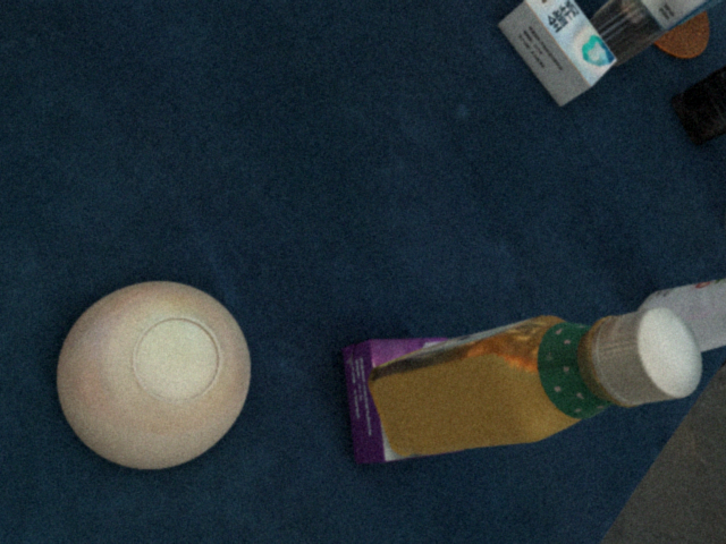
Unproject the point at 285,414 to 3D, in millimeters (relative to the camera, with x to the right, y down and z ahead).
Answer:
(-53, 96, 439)

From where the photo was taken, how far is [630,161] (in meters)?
0.700

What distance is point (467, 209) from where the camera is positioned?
571 mm

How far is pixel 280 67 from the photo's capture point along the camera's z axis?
516 millimetres

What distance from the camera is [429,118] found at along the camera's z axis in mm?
578

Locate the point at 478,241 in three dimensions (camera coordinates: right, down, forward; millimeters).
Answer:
(99, -26, 566)

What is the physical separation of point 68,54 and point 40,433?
0.250 m

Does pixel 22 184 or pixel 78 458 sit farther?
pixel 22 184

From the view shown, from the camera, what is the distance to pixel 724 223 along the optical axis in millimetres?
751

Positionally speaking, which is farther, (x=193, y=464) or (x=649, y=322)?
(x=193, y=464)

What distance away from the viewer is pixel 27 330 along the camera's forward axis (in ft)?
1.234

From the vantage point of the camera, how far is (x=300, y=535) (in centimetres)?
42.2

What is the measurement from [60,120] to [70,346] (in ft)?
0.508

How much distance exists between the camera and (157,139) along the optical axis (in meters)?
0.448

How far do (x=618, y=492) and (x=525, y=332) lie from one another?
31.5 cm

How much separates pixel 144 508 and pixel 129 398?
8.2 centimetres

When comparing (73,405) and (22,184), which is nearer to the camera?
(73,405)
